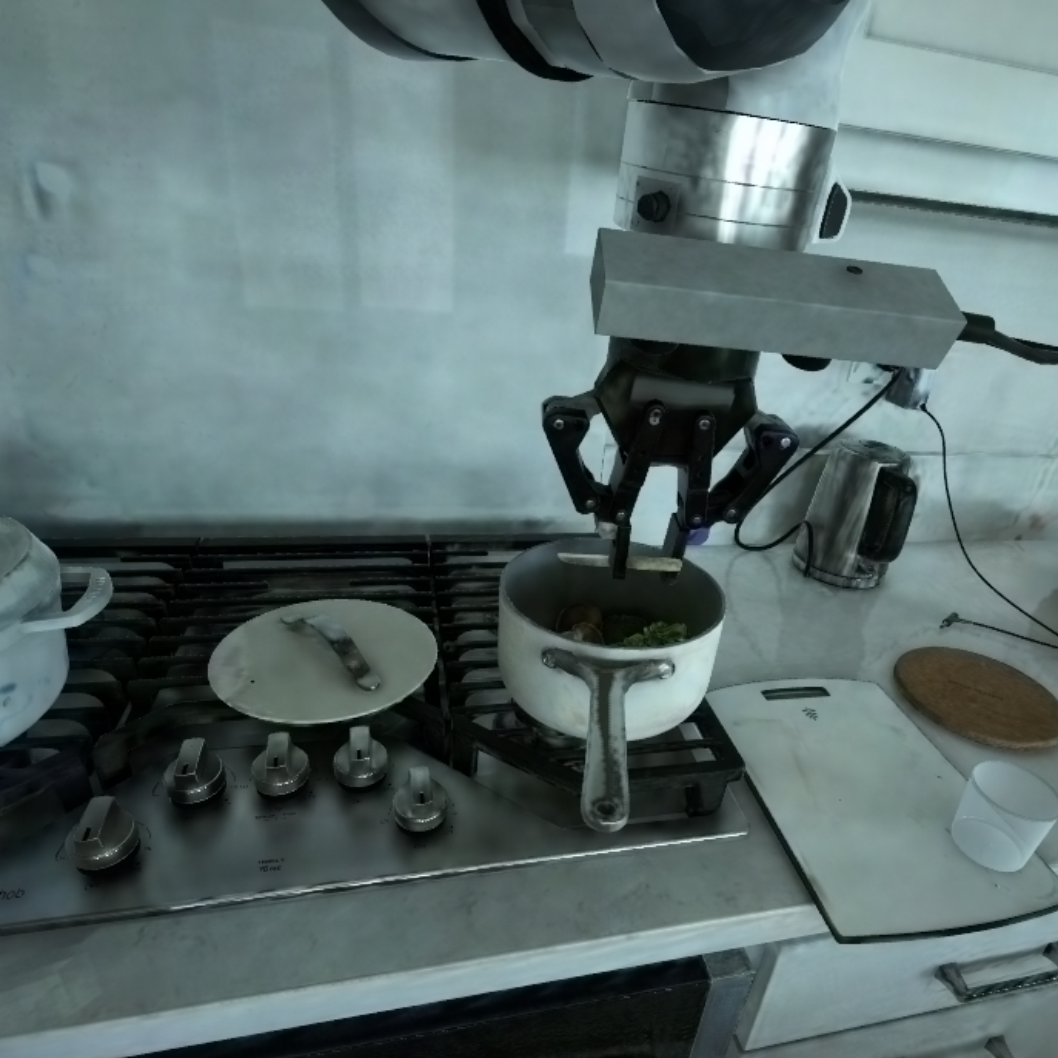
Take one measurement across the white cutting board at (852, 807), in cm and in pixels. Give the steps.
Physical size ≈ 30.8 cm
Edges: (736, 684), (970, 933)
Size in the image = √((970 − 736)² + (933 − 684)²) = 342 px
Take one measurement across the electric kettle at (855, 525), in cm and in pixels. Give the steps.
Physical size ≈ 19.3 cm
Edges: (839, 575), (883, 443)
Size in the image = √((883 − 839)² + (575 − 443)²) = 139 px
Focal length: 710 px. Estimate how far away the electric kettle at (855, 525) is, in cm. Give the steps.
Distance from the camera = focal length × physical size ÷ size in the image = 710 × 19.3 ÷ 139 = 98.6 cm
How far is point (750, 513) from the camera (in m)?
1.106
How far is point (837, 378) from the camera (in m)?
1.053
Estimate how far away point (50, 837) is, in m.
0.514
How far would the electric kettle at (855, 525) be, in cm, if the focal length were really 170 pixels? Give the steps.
Distance from the camera = focal length × physical size ÷ size in the image = 170 × 19.3 ÷ 139 = 23.6 cm
